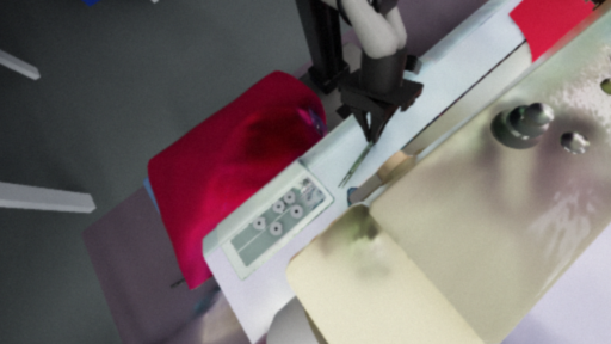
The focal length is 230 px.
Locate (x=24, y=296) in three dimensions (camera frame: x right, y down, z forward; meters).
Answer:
(-1.382, 0.613, 1.433)

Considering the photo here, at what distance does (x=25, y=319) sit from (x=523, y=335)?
203.0 cm

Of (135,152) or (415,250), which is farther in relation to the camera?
(135,152)

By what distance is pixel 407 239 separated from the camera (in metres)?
0.14

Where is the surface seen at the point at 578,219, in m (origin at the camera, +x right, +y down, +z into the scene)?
(0.159, 0.027, 0.116)

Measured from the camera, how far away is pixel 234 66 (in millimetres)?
1517

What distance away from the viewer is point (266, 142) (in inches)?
32.79

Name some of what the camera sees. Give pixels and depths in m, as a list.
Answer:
- beige sewing machine (492,208): 0.128 m

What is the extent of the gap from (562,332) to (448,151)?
35.9 cm

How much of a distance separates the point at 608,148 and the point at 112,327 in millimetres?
1729

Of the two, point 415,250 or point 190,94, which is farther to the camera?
point 190,94

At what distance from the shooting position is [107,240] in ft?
4.61

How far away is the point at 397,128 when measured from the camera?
1.300 feet

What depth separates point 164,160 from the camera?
36.72 inches

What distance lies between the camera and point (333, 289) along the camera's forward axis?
150mm

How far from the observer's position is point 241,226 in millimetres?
422

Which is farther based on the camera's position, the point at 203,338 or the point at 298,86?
the point at 203,338

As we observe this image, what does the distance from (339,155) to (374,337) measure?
0.987ft
